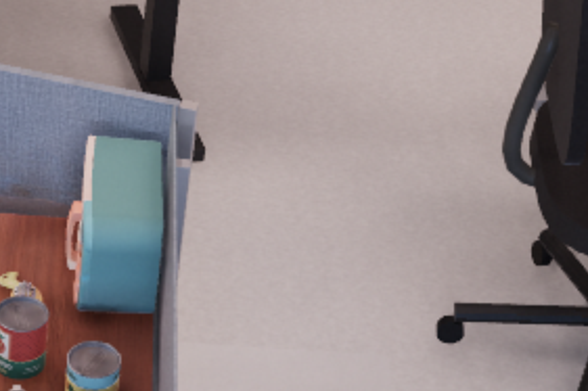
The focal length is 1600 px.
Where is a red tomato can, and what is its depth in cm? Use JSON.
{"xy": [21, 331], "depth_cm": 192.9}
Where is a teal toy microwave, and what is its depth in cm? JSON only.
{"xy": [103, 268], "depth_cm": 202.4}
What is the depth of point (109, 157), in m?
2.121
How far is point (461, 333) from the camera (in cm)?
321.2
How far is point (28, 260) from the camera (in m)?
2.165
